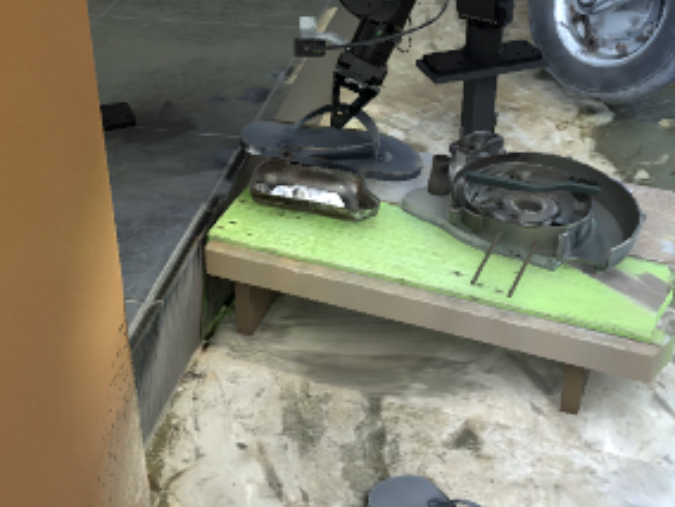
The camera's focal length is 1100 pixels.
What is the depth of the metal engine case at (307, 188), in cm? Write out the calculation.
True size: about 18.3 cm
Endpoints: (250, 178), (379, 202)
Size in pixels = sqrt((379 - 250)^2 + (202 - 178)^2) = 131 px
Depth = focal length * true size / size in pixels = 1100 * 18.3 / 131 = 153.7 cm
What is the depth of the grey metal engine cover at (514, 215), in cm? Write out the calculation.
True size: about 26.7 cm
Endpoints: (432, 169), (609, 268)
Size in pixels = sqrt((609 - 432)^2 + (268 - 169)^2) = 203 px
Depth = focal length * true size / size in pixels = 1100 * 26.7 / 203 = 144.7 cm
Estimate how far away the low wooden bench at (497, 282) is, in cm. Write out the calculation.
True size: about 56.8 cm
Endpoints: (209, 239), (665, 308)
Size in pixels = sqrt((665 - 209)^2 + (308 - 239)^2) = 461 px
Depth = focal length * true size / size in pixels = 1100 * 56.8 / 461 = 135.5 cm
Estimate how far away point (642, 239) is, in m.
1.435
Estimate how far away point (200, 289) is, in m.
1.424
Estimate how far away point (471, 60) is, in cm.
183.4
